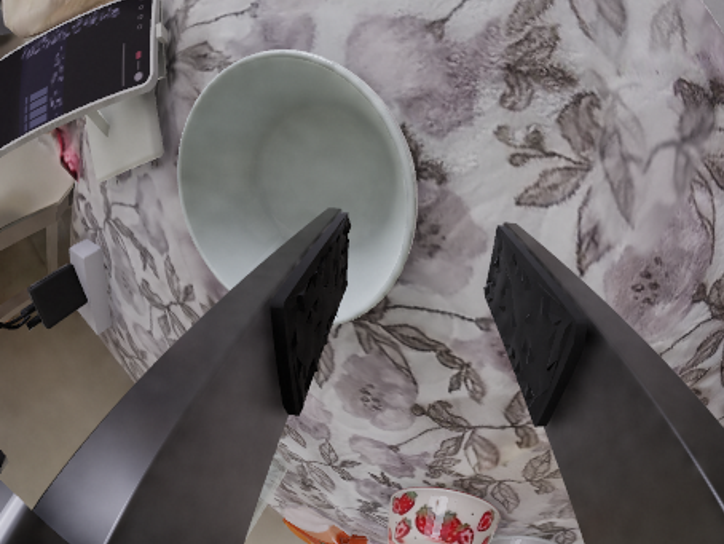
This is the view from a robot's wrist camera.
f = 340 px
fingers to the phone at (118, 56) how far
22.5 cm.

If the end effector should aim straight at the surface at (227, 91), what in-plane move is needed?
Left by 8.0 cm, up by 5.7 cm.

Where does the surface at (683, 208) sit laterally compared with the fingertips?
Right by 12.9 cm.

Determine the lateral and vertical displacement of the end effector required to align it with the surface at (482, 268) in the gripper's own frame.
Right by 3.3 cm, down by 3.2 cm.

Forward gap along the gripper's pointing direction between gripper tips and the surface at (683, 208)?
4.0 cm.

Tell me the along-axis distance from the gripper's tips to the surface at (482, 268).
6.8 cm.

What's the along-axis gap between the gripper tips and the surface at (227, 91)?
4.7 cm.

